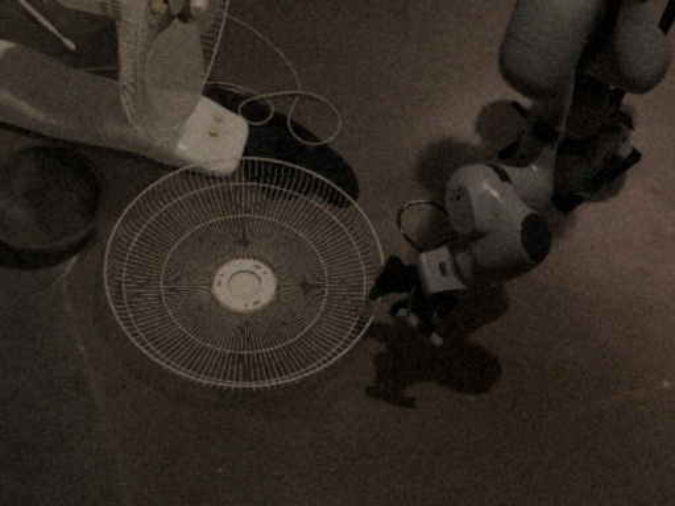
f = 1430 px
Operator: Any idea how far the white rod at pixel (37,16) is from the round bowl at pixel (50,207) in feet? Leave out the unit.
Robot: 1.5
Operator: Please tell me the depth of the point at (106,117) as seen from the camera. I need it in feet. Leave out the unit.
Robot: 8.2
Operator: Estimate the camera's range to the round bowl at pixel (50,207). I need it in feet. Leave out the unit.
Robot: 8.1
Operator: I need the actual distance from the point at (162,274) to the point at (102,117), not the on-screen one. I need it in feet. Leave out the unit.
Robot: 1.1
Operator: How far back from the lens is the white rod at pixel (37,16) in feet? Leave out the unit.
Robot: 8.9
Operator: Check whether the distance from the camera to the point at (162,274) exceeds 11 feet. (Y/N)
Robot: N
